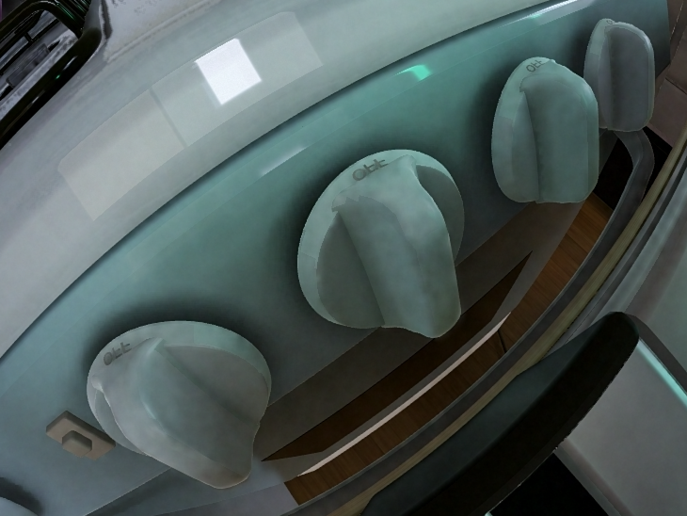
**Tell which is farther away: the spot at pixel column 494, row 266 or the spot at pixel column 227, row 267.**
spot at pixel column 494, row 266

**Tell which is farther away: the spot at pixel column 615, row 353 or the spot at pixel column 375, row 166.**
spot at pixel column 375, row 166

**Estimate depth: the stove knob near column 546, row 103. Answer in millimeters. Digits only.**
87

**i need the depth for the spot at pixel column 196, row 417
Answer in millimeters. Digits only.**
74

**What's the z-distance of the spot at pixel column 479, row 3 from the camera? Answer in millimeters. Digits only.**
80

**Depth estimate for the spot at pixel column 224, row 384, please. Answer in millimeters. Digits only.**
83

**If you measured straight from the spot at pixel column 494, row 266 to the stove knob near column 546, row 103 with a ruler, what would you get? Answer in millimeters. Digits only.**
181

